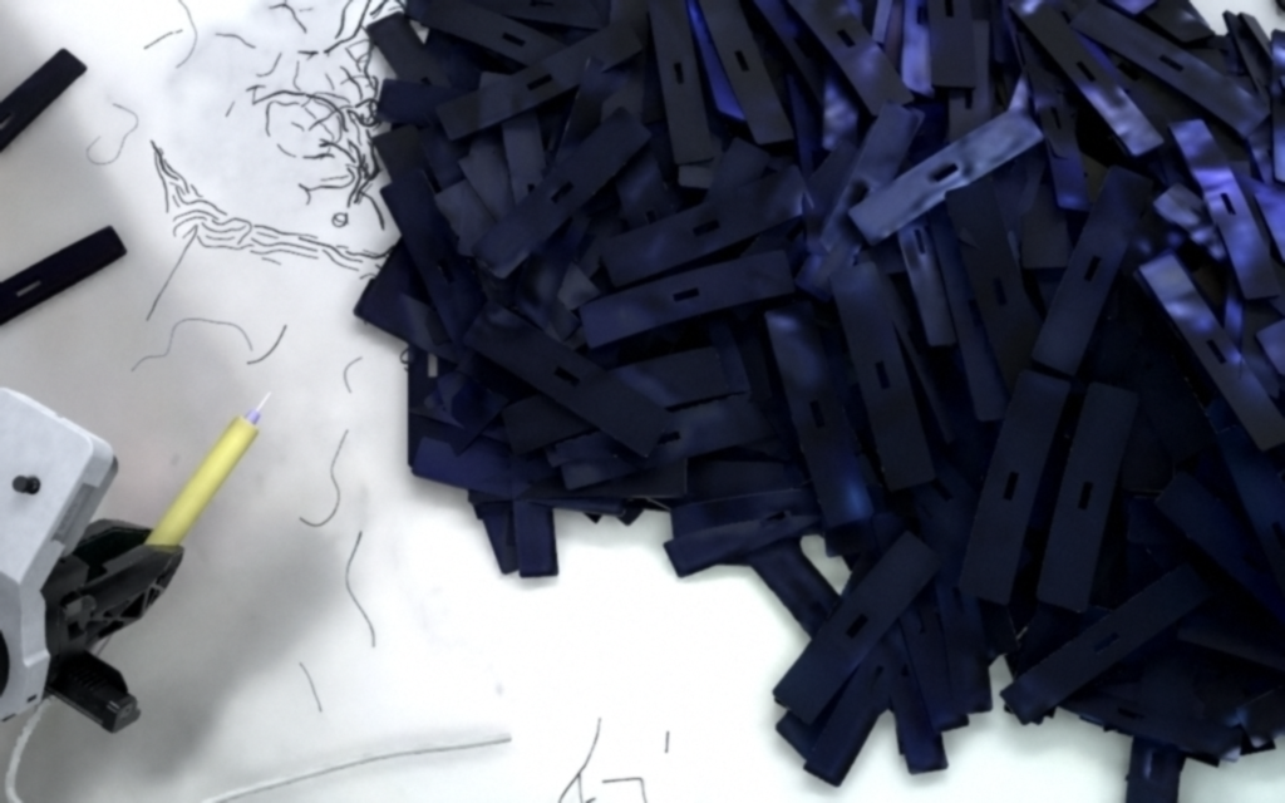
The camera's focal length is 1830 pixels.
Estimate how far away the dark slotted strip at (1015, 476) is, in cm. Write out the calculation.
Physical size: about 9.8 cm
Endpoints: (981, 598), (1044, 375)
Size in the image = sqrt((1044 - 981)^2 + (598 - 375)^2) = 232 px
Distance = focal length * physical size / size in the image = 1830 * 9.8 / 232 = 77.3 cm
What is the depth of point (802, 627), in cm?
78.6
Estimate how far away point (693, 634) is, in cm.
79.0
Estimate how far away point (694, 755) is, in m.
0.772
